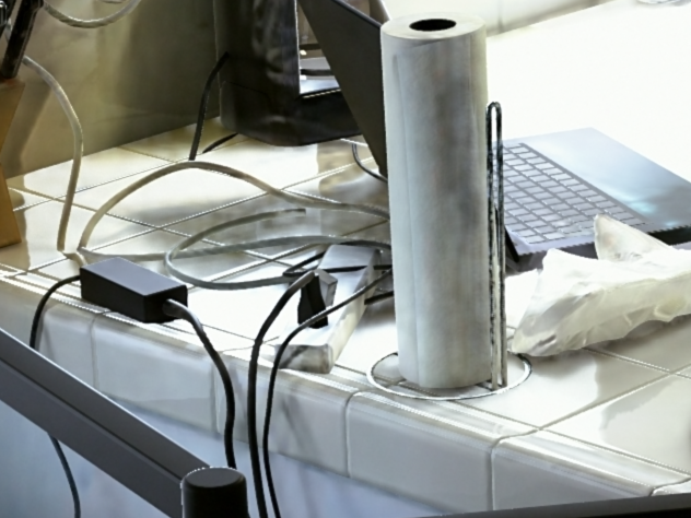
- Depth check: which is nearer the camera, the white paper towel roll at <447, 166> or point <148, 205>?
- The white paper towel roll at <447, 166>
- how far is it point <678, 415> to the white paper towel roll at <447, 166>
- 26 cm
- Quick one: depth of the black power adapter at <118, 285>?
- 267 cm
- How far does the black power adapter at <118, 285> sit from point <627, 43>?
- 99 cm
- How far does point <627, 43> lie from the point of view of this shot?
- 348 cm
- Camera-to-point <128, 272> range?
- 270 cm
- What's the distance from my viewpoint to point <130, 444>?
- 138 cm
